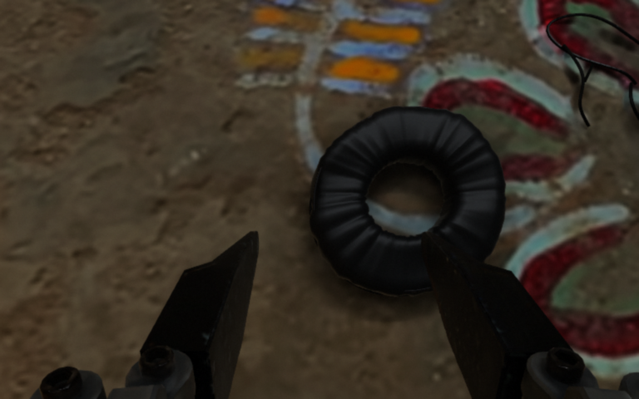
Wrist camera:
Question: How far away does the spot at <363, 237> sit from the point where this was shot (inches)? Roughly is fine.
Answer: 7

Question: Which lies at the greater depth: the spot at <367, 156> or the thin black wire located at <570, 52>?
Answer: thin black wire located at <570, 52>

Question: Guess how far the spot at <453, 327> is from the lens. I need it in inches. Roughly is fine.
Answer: 4

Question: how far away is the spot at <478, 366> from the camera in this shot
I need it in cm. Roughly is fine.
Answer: 8

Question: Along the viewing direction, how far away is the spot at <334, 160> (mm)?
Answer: 175

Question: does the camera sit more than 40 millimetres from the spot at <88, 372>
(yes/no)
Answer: yes

